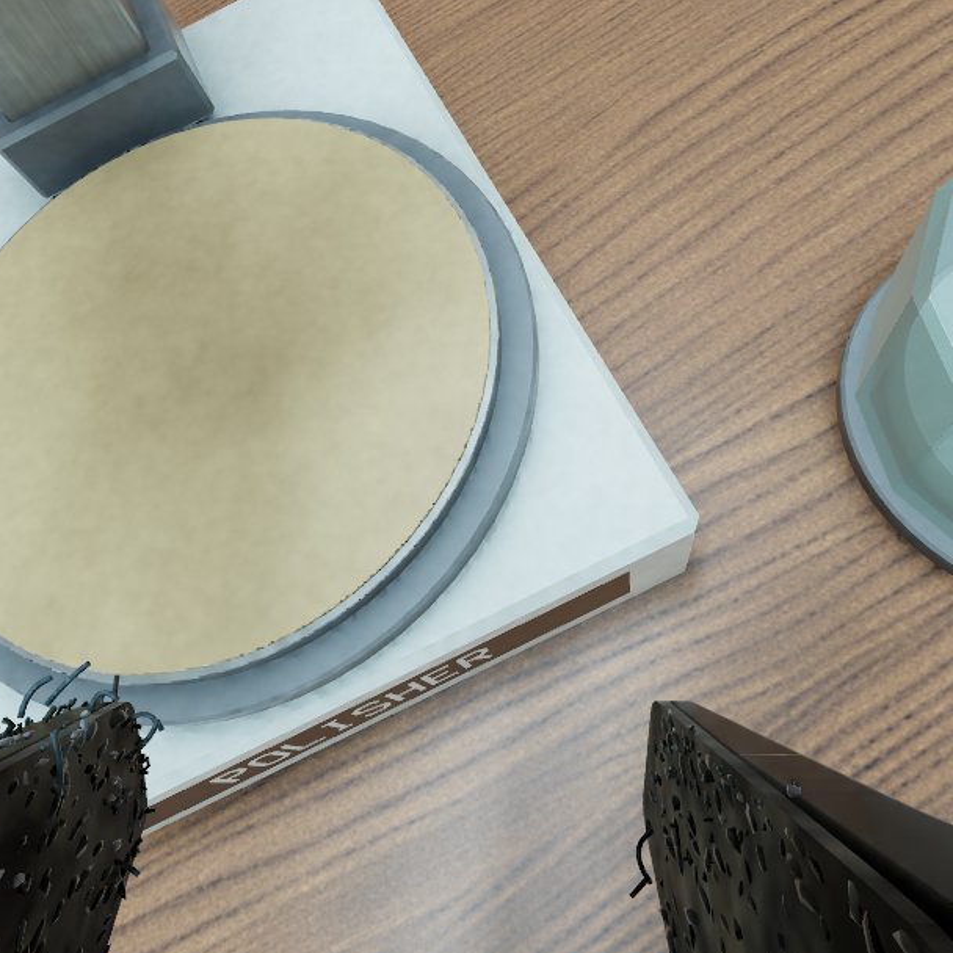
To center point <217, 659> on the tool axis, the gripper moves 0.049 m to the left and 0.043 m down.
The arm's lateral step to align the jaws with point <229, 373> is 0.054 m to the left.
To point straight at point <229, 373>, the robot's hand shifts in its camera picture up.
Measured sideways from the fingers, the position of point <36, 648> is 0.096 m to the left.
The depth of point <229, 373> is 0.212 m.
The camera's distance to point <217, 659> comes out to 0.183 m.
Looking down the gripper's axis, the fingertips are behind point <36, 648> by 0.102 m.
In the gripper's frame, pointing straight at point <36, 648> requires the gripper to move down.
